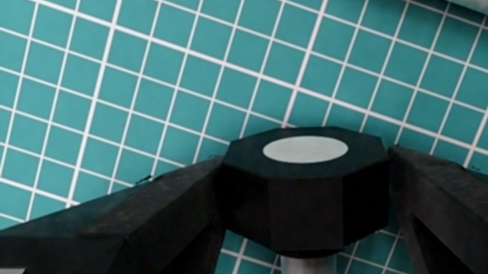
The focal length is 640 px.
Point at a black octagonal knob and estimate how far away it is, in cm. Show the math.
Pixel: (332, 167)
Opposite edges: (229, 230), (384, 227)
Span in the image = √((384 − 229)² + (230 − 227)²) = 155 px
Actual span ≈ 3.6 cm
Depth = focal length × actual span ÷ span in the image = 640 × 3.6 ÷ 155 = 14.9 cm
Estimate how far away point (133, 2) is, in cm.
16.5
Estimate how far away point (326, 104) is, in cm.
17.0
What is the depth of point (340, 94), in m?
0.170
